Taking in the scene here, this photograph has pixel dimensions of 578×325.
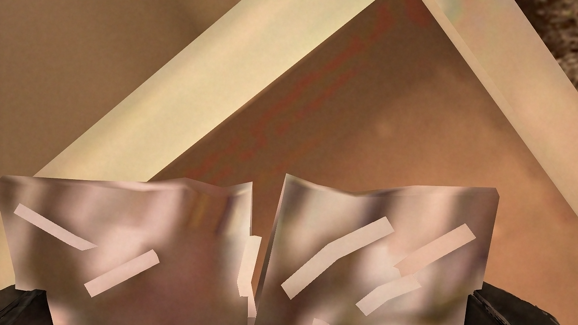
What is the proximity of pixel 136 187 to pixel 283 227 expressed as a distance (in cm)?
2.6

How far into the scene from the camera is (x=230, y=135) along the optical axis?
0.698ft

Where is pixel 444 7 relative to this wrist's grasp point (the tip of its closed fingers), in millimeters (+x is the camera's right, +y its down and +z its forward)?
(51, -67, 68)

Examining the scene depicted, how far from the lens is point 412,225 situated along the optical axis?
9.5cm

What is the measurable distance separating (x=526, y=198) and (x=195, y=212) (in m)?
0.154

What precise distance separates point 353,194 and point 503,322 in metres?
0.031

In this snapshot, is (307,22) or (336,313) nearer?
(336,313)

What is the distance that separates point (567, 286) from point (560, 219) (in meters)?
0.027

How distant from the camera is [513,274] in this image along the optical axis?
0.219m

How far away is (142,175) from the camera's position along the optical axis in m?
0.140

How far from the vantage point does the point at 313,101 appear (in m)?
0.208

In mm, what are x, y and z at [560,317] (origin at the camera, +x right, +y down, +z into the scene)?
(102, 58, 222)

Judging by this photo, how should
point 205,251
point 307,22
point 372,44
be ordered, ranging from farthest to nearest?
point 372,44, point 307,22, point 205,251

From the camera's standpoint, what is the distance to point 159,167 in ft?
0.456

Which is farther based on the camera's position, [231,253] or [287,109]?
[287,109]

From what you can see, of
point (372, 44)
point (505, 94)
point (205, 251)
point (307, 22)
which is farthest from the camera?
point (372, 44)

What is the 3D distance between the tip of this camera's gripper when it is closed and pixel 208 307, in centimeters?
1.4

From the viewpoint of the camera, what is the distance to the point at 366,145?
0.689 feet

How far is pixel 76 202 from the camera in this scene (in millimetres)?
94

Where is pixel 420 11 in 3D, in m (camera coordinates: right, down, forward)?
(0.044, -0.051, 0.197)

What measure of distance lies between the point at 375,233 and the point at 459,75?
12.4 centimetres

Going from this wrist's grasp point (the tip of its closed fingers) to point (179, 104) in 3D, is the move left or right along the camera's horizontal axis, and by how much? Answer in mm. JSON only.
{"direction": "left", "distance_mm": 20}

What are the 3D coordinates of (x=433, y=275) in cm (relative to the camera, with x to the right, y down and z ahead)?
(2.3, 1.8, 9.4)

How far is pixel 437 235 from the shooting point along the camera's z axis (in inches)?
3.75

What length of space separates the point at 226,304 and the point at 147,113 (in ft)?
0.193
